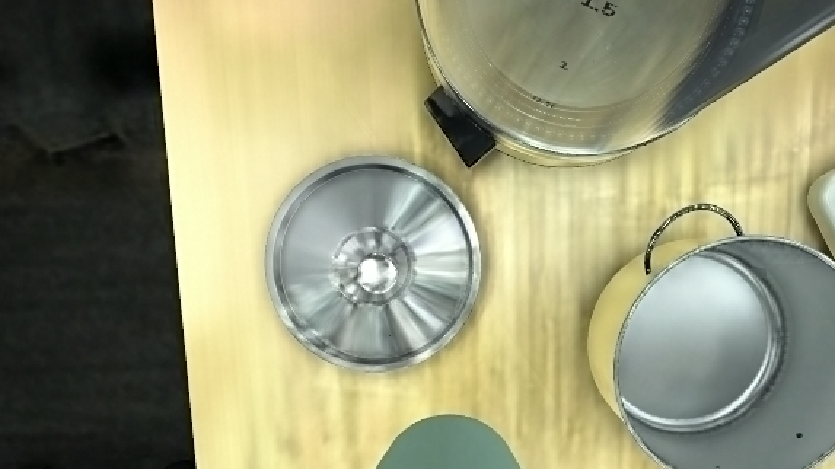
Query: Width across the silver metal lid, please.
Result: Around 11.8 centimetres
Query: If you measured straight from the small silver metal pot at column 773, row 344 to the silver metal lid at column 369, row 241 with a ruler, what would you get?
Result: Around 23.5 centimetres
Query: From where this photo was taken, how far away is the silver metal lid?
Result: Around 24.6 centimetres
